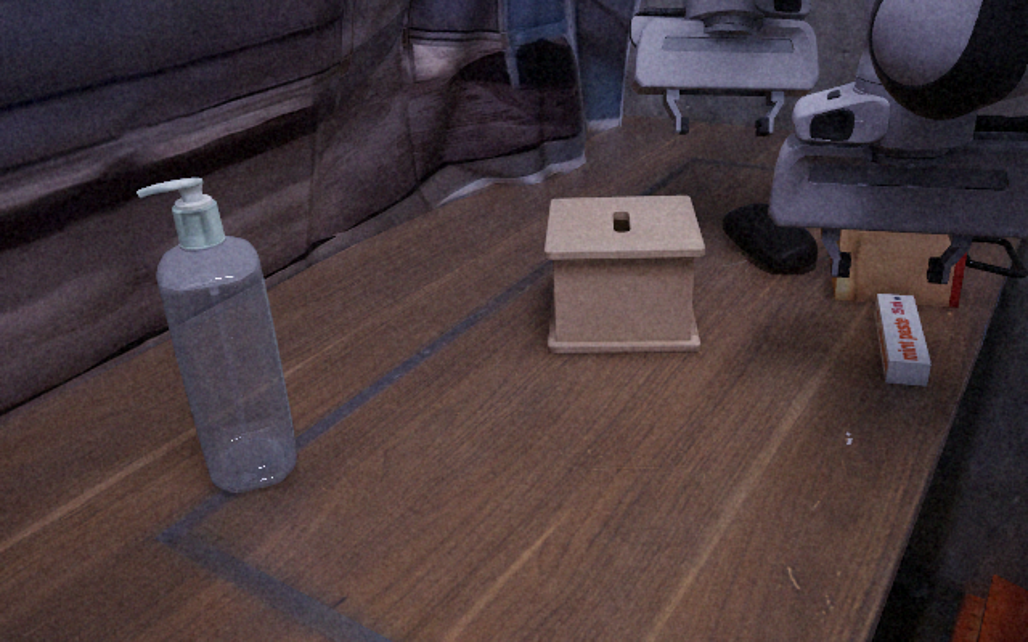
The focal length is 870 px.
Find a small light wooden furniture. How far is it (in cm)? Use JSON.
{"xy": [607, 281], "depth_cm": 82.9}
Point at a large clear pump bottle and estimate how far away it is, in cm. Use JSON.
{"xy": [232, 357], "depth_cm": 62.9}
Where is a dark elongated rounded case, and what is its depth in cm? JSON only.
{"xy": [749, 219], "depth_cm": 106.2}
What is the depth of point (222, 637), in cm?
55.4
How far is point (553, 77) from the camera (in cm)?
130.1
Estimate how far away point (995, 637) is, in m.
1.48
